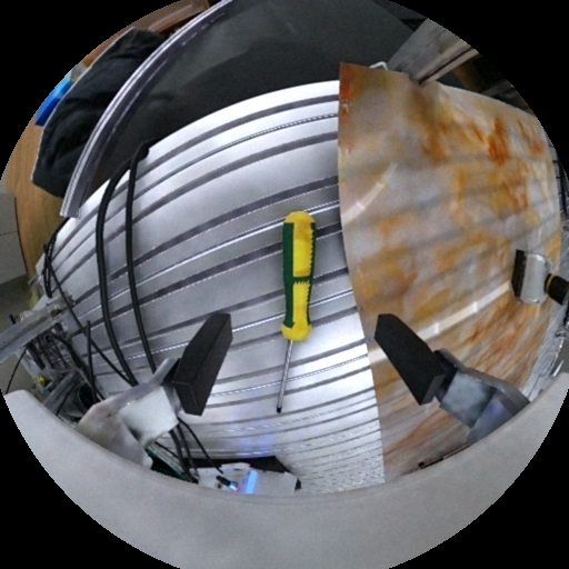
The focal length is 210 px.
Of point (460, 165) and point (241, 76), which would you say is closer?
point (460, 165)

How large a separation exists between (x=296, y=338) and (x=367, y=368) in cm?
11.4

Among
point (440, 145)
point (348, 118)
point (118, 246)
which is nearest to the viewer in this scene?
point (348, 118)

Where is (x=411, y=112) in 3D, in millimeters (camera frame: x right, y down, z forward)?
(105, -141, 107)

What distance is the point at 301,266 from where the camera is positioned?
0.500ft

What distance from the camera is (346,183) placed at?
5.37 inches

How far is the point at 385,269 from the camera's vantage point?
7.08 inches

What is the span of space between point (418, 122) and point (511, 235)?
230 millimetres

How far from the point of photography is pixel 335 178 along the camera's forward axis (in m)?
0.16

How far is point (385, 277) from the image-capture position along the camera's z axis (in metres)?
0.18

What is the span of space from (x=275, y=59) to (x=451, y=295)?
0.41 metres

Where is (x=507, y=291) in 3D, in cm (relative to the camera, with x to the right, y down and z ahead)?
(34.8, 1.1, 19.2)

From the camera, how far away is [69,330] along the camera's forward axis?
20.3 centimetres

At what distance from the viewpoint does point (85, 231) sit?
0.16 m

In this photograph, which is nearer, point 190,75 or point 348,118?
point 348,118

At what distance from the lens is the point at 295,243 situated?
0.15 metres

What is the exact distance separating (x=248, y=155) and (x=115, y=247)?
16.8cm
